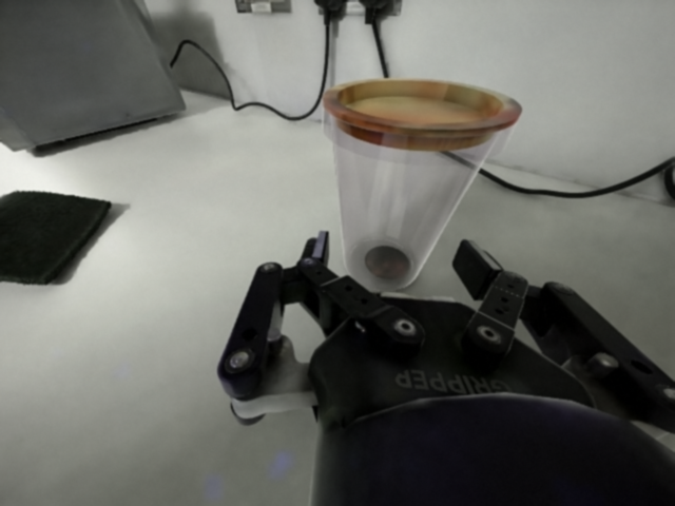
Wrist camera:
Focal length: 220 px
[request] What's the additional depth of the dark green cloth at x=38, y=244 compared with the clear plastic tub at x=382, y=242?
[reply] 6.6 cm
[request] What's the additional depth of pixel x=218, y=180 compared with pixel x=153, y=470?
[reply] 20.6 cm
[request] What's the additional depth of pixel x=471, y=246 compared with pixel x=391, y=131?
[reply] 4.7 cm
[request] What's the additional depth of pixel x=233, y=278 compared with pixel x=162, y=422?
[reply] 7.2 cm
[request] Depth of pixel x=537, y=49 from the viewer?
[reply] 27.0 cm
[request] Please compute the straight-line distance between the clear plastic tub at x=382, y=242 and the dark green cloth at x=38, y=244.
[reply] 32.0 cm
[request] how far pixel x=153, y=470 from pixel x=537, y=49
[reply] 51.6 cm
